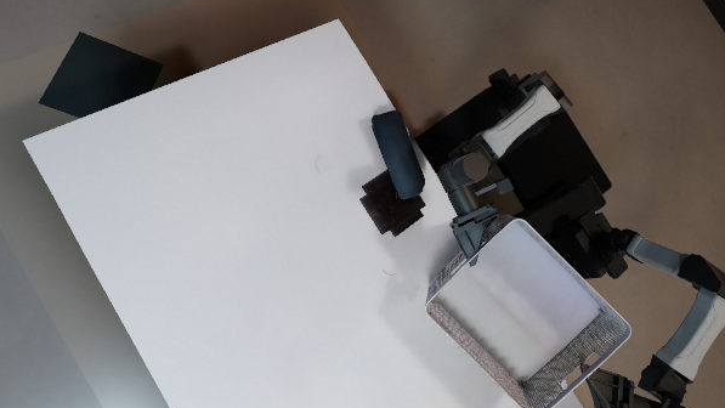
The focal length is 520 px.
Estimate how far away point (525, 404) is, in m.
1.088
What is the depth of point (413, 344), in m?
1.153
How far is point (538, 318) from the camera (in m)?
1.164
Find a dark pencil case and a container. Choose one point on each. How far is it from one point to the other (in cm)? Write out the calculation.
Dark pencil case: at (397, 158), depth ≈ 121.5 cm
Container: at (485, 305), depth ≈ 116.9 cm
Difference across the image ≈ 38.6 cm
Depth difference = 121.5 − 116.9 = 4.6 cm
Total distance = √(difference across the image² + depth difference²) = √(38.6² + 4.6²) = 38.9 cm
